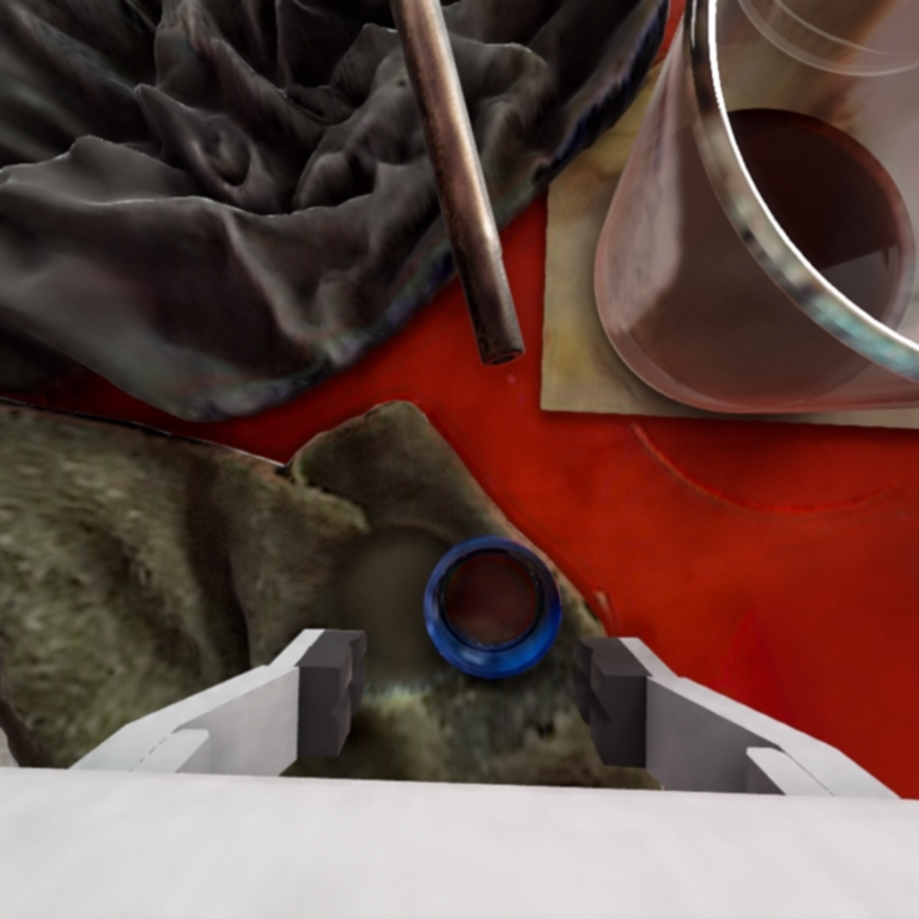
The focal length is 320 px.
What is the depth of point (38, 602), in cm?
9.0
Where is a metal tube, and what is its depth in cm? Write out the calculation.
Position in the image: (452, 192)
Edges: (435, 185), (482, 174)
Size in the image = √((482 − 435)² + (185 − 174)²) = 48 px
Physical size ≈ 1.2 cm
Distance from the camera = focal length × physical size / size in the image = 320 × 1.2 / 48 = 8.0 cm
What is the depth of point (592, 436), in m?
0.11
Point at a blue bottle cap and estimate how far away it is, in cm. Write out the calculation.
Position in the image: (479, 619)
Edges: (430, 576), (555, 638)
Size in the image = √((555 − 430)² + (638 − 576)²) = 140 px
Physical size ≈ 4.1 cm
Distance from the camera = focal length × physical size / size in the image = 320 × 4.1 / 140 = 9.4 cm
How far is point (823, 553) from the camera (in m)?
0.11
